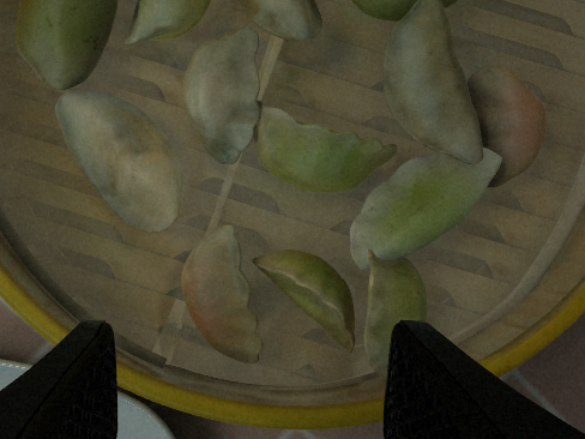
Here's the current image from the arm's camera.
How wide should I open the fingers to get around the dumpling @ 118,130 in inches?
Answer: About 1.2 inches.
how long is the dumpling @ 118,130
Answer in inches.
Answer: I make the dumpling @ 118,130 about 2.3 inches.
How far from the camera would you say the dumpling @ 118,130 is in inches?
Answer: I'd estimate 8.7 inches.
